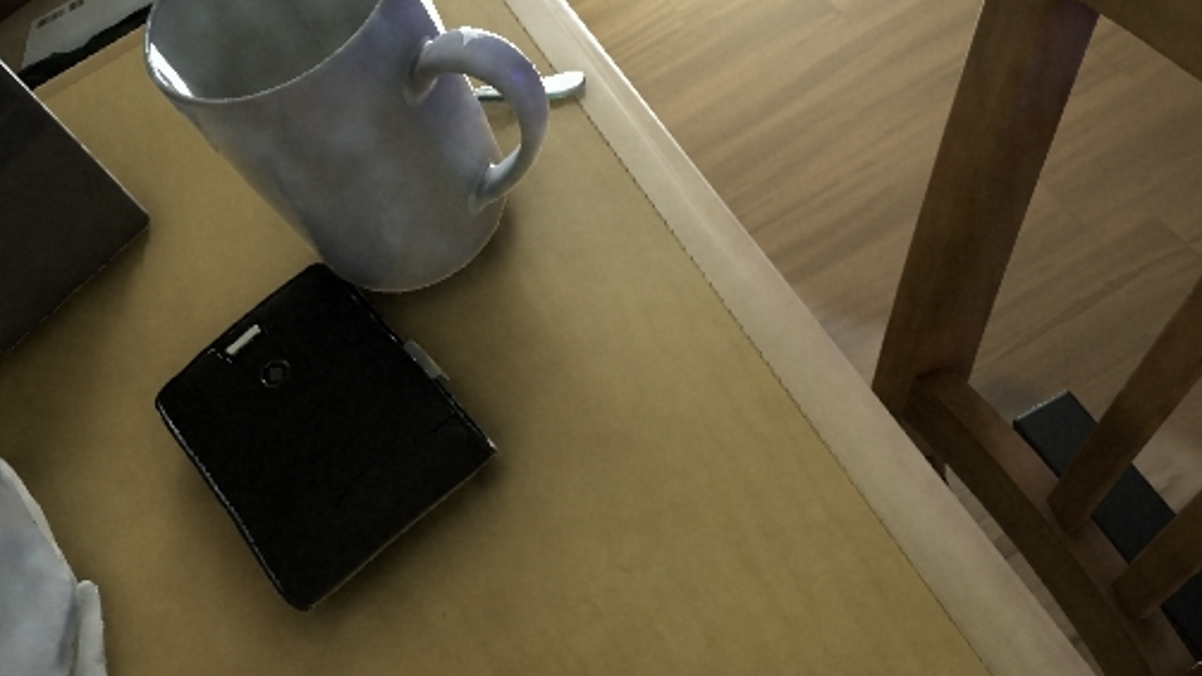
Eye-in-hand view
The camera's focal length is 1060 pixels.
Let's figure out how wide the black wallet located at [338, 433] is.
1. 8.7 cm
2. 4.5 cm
1.
